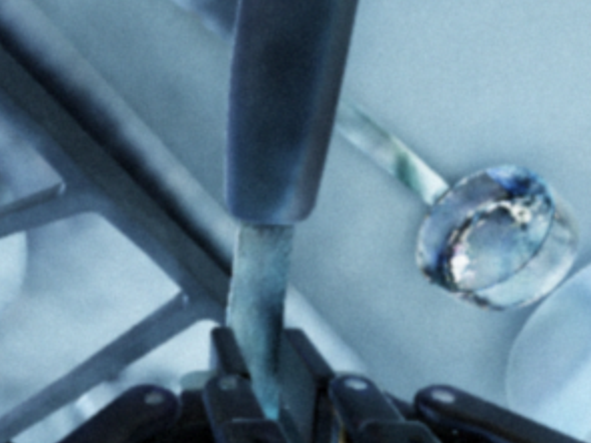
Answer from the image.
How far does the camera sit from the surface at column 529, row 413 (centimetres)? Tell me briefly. Depth: 26.2 cm.
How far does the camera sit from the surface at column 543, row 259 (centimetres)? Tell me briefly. Depth: 18.6 cm.
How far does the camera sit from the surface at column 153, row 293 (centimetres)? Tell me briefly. Depth: 27.1 cm.
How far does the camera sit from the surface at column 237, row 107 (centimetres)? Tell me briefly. Depth: 13.8 cm.
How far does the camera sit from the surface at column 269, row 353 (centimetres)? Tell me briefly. Depth: 16.8 cm.
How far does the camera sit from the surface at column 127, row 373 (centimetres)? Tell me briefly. Depth: 29.8 cm.
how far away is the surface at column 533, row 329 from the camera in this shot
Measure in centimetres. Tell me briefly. 26.4 cm from the camera.
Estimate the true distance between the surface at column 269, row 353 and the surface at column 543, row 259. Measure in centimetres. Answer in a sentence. It comes to 9.3 cm.
